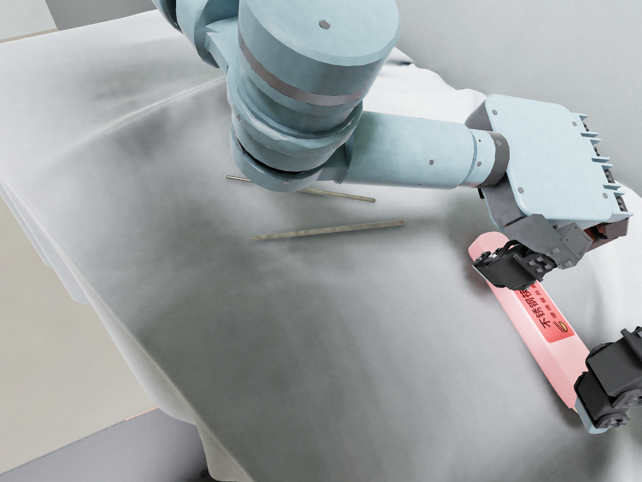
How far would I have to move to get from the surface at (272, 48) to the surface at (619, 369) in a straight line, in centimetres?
About 27 centimetres apart.

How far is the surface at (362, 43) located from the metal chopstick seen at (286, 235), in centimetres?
Best guess: 25 centimetres.

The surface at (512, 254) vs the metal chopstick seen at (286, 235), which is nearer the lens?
Should be the surface at (512, 254).

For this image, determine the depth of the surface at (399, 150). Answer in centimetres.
The depth is 21 centimetres.

